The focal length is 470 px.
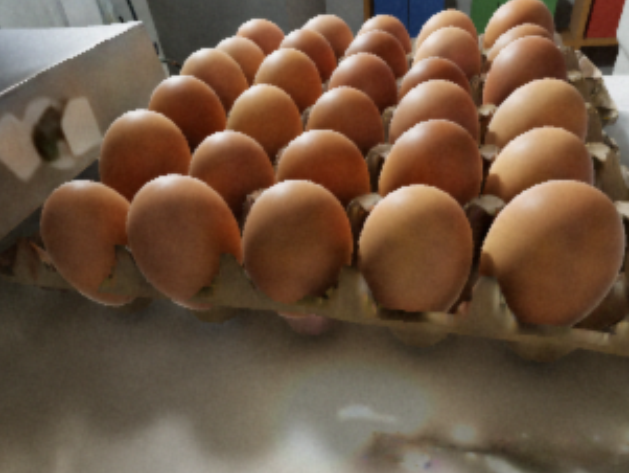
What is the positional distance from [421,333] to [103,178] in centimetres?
16.6

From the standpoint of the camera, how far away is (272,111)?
25.8 cm

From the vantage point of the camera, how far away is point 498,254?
0.158 metres

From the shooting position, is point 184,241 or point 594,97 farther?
point 594,97

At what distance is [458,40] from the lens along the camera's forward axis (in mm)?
301

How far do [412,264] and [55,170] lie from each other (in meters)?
0.225

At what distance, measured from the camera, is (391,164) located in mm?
204

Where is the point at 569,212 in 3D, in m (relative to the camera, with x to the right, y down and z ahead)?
(0.079, -0.005, 0.145)

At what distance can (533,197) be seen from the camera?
0.154 meters

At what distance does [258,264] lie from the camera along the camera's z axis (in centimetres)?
17.6

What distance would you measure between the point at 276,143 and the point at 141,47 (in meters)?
0.169

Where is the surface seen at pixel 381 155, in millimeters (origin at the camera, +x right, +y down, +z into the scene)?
(33, -34, 232)

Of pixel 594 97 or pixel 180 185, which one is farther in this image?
pixel 594 97

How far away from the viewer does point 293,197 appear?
172 millimetres

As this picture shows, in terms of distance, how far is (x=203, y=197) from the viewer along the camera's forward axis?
0.618ft

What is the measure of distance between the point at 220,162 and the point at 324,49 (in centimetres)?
15.5

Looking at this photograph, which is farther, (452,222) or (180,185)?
(180,185)
